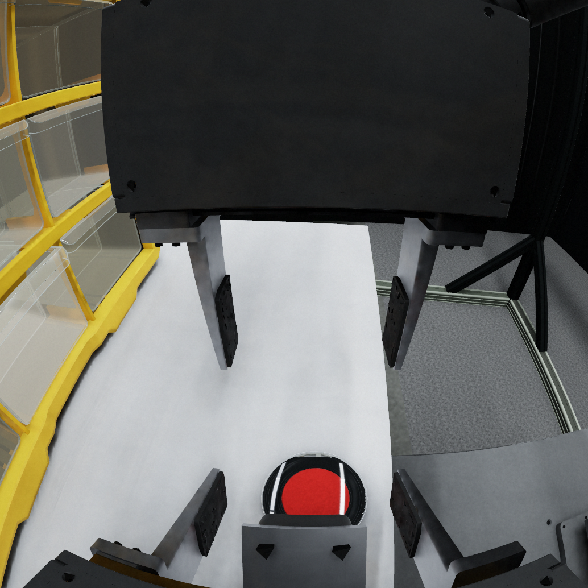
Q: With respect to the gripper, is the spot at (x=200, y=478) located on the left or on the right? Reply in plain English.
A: With respect to the fingers, the spot at (x=200, y=478) is located on the left.
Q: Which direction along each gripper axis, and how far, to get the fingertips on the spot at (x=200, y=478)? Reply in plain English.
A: The TCP reaches the spot at (x=200, y=478) after a tool-frame translation of 68 millimetres to the left, 14 millimetres down and 26 millimetres forward.
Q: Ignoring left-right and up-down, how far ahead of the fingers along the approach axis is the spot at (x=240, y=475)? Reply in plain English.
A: The remaining forward travel before the fingers are even with the spot at (x=240, y=475) is 30 millimetres.
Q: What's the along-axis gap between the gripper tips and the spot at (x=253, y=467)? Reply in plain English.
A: Depth-wise, along the approach, the spot at (x=253, y=467) lies in front of the fingers by 35 millimetres.
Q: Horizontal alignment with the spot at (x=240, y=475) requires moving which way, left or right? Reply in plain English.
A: Relative to the gripper, the spot at (x=240, y=475) is on the left.
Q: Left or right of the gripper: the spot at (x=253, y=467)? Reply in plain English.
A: To line up with the spot at (x=253, y=467), the gripper must shift left.
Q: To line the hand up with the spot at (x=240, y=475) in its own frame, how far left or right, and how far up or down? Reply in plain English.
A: In the gripper's frame, pointing the fingers straight at the spot at (x=240, y=475) calls for a shift of 43 millimetres to the left and 10 millimetres down.
